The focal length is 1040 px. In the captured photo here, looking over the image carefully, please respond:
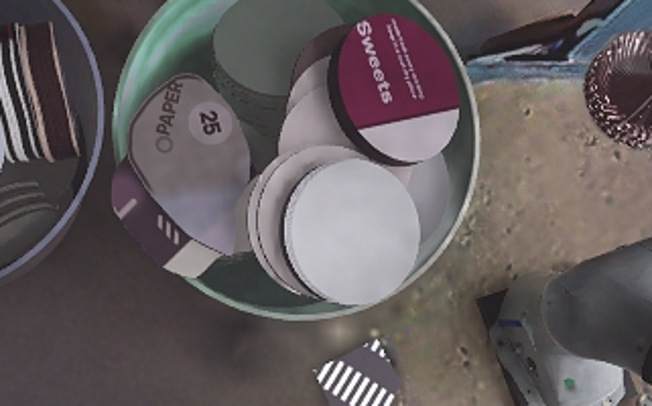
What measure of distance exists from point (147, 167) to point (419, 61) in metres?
0.372

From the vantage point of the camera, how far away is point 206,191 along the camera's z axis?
1282mm

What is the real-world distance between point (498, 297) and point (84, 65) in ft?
2.216

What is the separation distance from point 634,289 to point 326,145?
39.8 cm

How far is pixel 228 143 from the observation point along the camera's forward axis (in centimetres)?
130.3

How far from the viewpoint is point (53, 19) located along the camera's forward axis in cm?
135.6

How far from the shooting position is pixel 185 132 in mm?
1291

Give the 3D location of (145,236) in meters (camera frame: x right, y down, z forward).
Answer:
(-0.219, 0.041, 1.259)

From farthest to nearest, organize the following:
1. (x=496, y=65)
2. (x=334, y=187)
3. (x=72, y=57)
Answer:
(x=496, y=65) > (x=72, y=57) > (x=334, y=187)

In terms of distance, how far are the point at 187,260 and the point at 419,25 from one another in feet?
1.483

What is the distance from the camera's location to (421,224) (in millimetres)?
1368

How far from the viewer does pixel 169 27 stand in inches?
54.61

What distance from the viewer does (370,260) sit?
1.278 metres

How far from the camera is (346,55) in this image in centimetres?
129.3

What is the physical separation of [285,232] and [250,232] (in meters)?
0.044

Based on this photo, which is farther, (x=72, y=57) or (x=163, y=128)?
(x=72, y=57)

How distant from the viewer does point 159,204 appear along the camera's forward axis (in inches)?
49.75

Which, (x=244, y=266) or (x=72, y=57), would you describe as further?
(x=244, y=266)

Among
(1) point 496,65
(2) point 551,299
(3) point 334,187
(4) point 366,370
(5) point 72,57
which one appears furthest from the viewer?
(1) point 496,65

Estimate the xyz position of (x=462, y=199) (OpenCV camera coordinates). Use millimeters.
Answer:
(174, -4, 1356)

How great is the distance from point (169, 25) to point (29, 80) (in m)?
0.222

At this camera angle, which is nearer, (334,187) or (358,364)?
(334,187)

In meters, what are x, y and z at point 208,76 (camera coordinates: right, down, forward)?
(-0.177, -0.191, 1.566)
